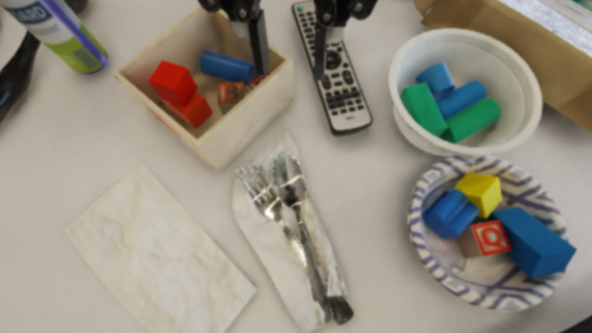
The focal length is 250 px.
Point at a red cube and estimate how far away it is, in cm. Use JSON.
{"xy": [169, 90], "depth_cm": 25.4}
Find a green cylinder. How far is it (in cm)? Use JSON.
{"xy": [469, 126], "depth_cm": 27.0}
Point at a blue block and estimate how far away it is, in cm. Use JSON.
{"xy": [552, 256], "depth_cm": 20.9}
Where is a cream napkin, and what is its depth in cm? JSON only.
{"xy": [300, 296], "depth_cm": 24.1}
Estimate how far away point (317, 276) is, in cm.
24.9
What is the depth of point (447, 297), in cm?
25.4
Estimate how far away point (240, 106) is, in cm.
24.3
